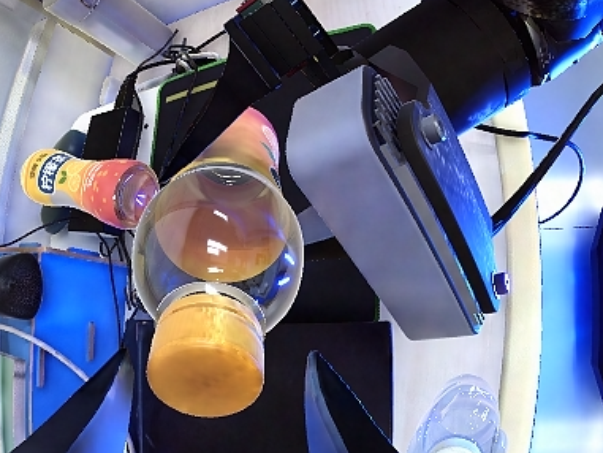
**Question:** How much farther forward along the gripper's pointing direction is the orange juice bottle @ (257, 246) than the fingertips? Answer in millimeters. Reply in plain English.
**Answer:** Moving straight along its axis, the tool tip reaches the level of the orange juice bottle @ (257, 246) after 29 mm.

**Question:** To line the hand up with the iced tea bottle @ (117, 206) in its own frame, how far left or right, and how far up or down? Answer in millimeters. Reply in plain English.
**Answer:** The alignment correction needed for the iced tea bottle @ (117, 206) in the tool frame is 120 mm to the left and 71 mm down.

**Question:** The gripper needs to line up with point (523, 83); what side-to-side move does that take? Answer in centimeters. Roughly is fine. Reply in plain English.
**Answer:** Measured left/right from the fingertips, point (523, 83) sits 11 cm to the right.

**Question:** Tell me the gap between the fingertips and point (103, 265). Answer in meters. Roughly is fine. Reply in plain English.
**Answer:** The distance from the fingertips to point (103, 265) is 0.35 m.

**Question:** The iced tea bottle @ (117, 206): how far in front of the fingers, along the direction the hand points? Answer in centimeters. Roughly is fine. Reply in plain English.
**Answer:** To be level with the iced tea bottle @ (117, 206), the gripper must still advance 26 cm.

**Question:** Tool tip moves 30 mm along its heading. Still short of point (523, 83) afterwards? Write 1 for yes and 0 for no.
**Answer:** 1

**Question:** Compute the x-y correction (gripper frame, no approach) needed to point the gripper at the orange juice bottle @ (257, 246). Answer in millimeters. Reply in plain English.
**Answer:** The sideways and vertical offset from the gripper's axis to the orange juice bottle @ (257, 246) is 9 mm to the right and 19 mm up.

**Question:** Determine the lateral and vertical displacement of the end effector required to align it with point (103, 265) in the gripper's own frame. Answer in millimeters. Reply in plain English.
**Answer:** The sideways and vertical offset from the gripper's axis to point (103, 265) is 155 mm to the left and 149 mm down.

